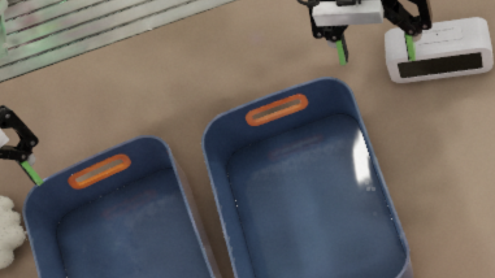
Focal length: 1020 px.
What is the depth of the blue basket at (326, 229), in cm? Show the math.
Actual size ≈ 21.4 cm
Edges: (223, 234), (384, 181)
Size in the image = sqrt((384 - 223)^2 + (234 - 181)^2) = 169 px
Distance from the camera = focal length * actual size / size in the image = 1020 * 21.4 / 169 = 129.2 cm
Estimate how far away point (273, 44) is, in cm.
143.3
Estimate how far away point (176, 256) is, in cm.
127.8
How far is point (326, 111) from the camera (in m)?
1.334
